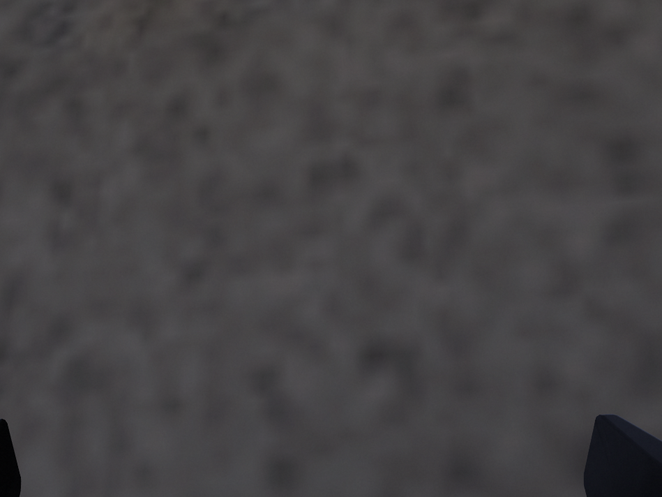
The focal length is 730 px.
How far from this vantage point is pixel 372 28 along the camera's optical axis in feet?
0.901

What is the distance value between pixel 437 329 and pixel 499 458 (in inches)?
1.65

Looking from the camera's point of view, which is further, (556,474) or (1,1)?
(1,1)

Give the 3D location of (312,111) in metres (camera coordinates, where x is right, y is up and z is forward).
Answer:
(-0.007, 0.050, 0.267)

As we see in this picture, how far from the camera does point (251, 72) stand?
27.8cm

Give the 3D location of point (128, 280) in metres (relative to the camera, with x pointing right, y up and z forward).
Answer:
(-0.071, -0.011, 0.256)

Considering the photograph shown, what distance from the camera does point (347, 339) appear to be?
23.4 cm

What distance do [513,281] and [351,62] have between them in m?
0.102

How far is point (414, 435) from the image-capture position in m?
0.220

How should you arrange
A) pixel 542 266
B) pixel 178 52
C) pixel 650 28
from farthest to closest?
pixel 178 52, pixel 650 28, pixel 542 266

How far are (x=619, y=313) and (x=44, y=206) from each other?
0.204 meters

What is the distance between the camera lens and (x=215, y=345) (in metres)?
0.242

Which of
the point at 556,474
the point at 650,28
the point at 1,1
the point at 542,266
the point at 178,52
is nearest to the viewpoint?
the point at 556,474

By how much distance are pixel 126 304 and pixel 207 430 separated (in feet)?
0.176

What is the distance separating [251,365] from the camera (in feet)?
0.777

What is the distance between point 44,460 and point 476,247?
157 millimetres

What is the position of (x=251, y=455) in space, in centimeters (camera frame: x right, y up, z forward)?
(-2.5, -6.4, 22.7)

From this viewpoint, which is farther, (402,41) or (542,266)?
(402,41)

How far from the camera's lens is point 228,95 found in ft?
0.907

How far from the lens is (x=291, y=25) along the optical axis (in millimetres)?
282

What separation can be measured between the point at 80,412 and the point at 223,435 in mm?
51

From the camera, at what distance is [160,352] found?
24.4cm

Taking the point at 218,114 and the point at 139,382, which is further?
the point at 218,114
